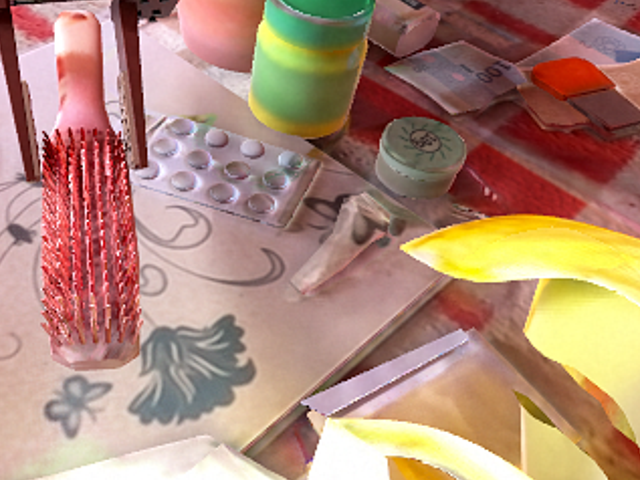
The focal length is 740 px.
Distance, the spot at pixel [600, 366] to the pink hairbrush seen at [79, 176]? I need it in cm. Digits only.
21.2

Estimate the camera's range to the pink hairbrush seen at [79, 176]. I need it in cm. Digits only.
30.4

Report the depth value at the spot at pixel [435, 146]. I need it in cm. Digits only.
44.2

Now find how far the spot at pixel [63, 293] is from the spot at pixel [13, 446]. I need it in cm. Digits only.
8.6

